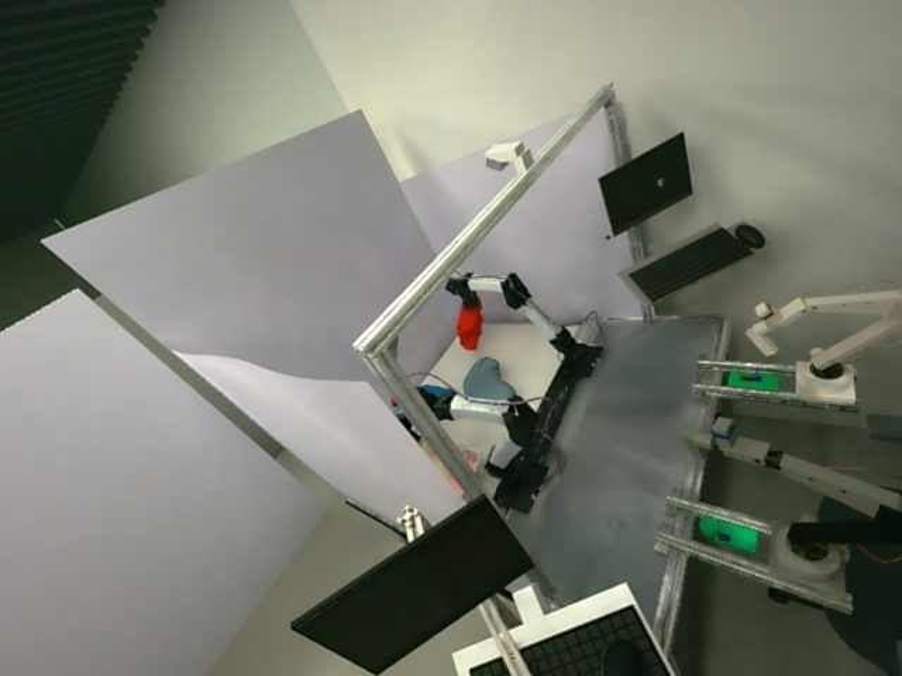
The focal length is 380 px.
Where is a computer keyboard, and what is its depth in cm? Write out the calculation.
Location: (705, 255)
Edges: (641, 288), (738, 240)
Size in the image = √((738 − 641)² + (288 − 240)²) = 108 px
Real size ≈ 35.0 cm
Depth = focal length × real size ÷ size in the image = 380 × 35.0 ÷ 108 = 123.1 cm
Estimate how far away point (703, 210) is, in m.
1.40
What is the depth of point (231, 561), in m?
1.36
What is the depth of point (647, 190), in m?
1.25
